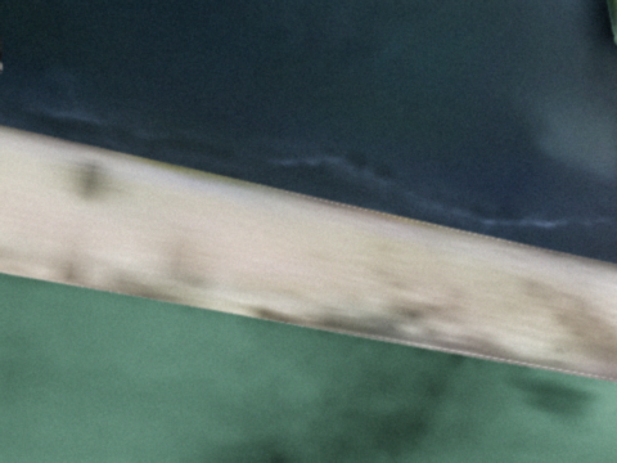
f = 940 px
how to center the jaws on the spot at pixel column 291, row 109? left or right, up or down, how much Right: 0.037 m / up: 0.065 m.
Please find the distance between the spot at pixel column 17, row 208 and the gripper's fingertips. Approximately 0.097 m.
To center the gripper's aim on the spot at pixel column 142, row 229, which vertical direction in the camera picture? Up.
How far is the spot at pixel column 142, row 229 in front of your fingers, counting only the gripper's forward direction? Approximately 0.102 m.
